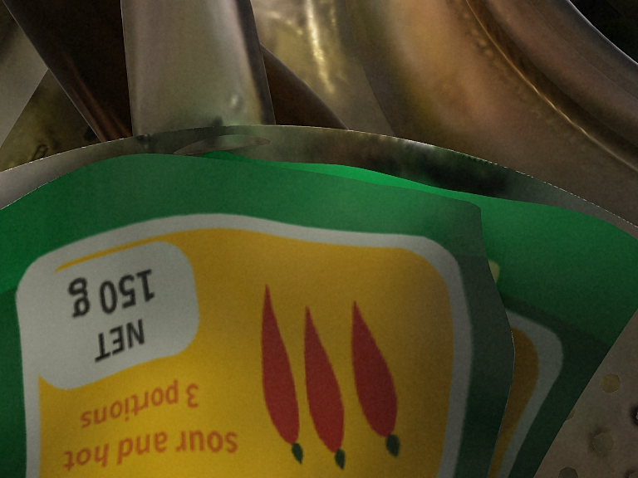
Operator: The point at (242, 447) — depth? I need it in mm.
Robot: 192 millimetres
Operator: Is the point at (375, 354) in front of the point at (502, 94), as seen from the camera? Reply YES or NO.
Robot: YES
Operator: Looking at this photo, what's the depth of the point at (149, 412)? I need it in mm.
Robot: 197 millimetres
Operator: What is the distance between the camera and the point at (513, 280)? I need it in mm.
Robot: 204 millimetres
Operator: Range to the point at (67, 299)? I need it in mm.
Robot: 196 millimetres
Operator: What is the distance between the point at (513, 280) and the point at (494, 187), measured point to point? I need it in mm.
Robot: 28 millimetres
